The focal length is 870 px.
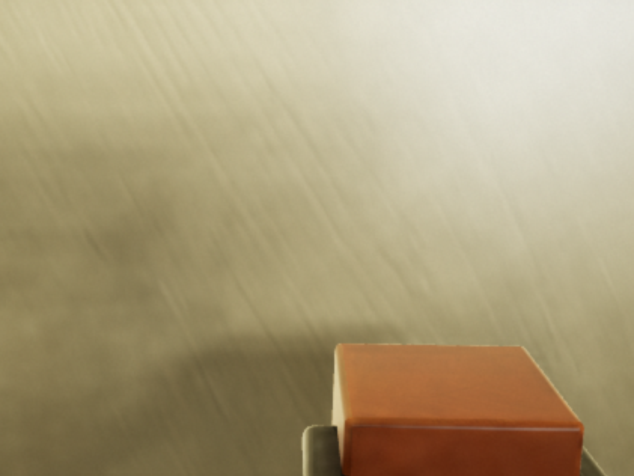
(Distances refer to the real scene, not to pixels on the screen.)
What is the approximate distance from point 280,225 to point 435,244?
1.61 inches

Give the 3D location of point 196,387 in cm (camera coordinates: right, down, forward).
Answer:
(-3.3, 4.1, 23.5)

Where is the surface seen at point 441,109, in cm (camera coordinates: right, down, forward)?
(3.1, -3.2, 21.9)

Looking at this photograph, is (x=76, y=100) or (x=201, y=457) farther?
(x=201, y=457)

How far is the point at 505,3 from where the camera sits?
0.214m

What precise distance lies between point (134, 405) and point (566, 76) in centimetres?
14.3

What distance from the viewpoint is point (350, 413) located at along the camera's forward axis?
5.62 inches

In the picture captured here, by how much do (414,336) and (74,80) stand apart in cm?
11.0

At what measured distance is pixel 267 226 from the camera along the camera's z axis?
22.6cm

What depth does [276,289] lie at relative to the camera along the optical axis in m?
0.229

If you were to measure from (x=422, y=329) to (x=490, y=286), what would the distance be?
0.069ft

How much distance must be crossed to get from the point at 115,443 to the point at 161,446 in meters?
0.013

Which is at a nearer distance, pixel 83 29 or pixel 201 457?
pixel 83 29

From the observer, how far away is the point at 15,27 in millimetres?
214

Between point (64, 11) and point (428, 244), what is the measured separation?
0.359ft

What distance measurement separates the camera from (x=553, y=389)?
156mm

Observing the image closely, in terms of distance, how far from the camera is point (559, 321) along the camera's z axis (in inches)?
9.14

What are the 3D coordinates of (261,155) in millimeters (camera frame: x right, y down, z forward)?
(-14, -21, 222)

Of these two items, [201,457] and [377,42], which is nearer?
[377,42]

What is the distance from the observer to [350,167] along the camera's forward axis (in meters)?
0.222

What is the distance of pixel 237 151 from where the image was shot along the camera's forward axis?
8.71 inches
